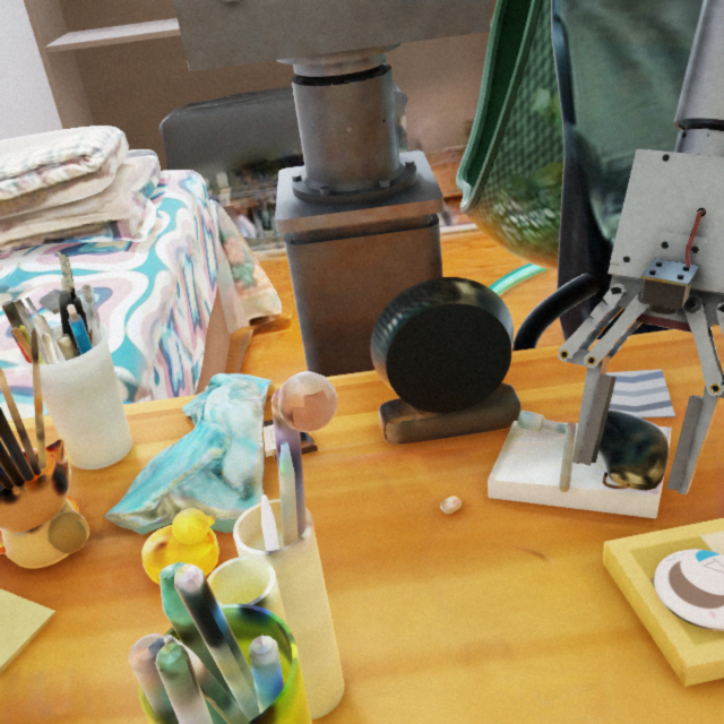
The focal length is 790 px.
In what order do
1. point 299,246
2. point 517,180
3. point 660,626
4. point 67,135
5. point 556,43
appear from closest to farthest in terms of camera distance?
point 660,626, point 299,246, point 556,43, point 517,180, point 67,135

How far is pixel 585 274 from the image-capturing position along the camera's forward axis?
3.180 ft

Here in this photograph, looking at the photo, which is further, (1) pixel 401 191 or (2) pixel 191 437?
(1) pixel 401 191

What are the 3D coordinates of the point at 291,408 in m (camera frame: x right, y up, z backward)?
(-0.030, -0.020, -0.330)

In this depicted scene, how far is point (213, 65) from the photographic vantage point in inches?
27.78

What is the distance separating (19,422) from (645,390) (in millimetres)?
479

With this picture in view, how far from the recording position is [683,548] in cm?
48.6

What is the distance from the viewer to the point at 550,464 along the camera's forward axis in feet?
1.860

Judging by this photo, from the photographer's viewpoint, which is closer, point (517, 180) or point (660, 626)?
point (660, 626)

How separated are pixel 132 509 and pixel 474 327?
286mm

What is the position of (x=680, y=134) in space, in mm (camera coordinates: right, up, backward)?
(202, 144, -501)

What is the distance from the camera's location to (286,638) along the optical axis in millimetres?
335

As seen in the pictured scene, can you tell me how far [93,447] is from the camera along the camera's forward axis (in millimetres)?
641

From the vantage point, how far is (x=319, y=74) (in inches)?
29.56

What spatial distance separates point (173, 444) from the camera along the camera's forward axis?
660mm

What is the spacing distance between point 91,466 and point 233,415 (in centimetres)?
12.5

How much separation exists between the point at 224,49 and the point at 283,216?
16.4 centimetres

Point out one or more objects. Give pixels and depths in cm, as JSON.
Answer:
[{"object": "folded quilt", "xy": [58, 179], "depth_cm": 162.1}, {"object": "white cup", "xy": [102, 437], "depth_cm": 64.0}, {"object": "blue cloth", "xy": [215, 454], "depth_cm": 62.0}, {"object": "black upright disc", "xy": [444, 351], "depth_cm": 58.3}, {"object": "fox cup", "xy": [29, 532], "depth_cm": 54.7}]
